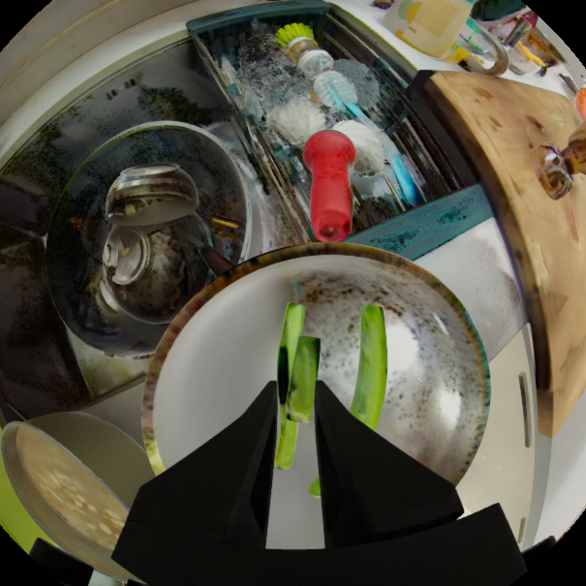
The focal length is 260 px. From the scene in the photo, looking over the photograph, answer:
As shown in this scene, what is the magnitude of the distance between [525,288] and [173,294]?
36.3 centimetres

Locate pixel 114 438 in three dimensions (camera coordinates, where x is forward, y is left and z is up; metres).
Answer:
(0.116, 0.112, -0.093)

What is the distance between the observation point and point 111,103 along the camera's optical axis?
21.3 centimetres

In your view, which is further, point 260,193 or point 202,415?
point 260,193

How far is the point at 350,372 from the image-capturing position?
15.5 centimetres

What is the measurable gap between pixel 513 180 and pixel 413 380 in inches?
7.65

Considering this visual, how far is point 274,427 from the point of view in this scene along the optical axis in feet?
0.298

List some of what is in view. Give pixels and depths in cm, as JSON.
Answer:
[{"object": "red handled brush", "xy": [347, 146], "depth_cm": 19.7}, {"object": "teal sink rack", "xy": [422, 231], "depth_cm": 16.3}]

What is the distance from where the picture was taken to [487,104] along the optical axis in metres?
0.157

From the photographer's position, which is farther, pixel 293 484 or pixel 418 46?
pixel 418 46

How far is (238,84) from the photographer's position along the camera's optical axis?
213 mm

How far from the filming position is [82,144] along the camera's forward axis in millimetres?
238

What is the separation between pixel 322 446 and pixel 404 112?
0.357 metres

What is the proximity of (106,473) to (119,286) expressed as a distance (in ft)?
0.736

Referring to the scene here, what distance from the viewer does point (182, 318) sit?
0.084 metres

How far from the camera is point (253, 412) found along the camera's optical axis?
0.072 meters

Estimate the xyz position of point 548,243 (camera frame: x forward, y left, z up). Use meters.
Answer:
(0.151, -0.240, 0.044)
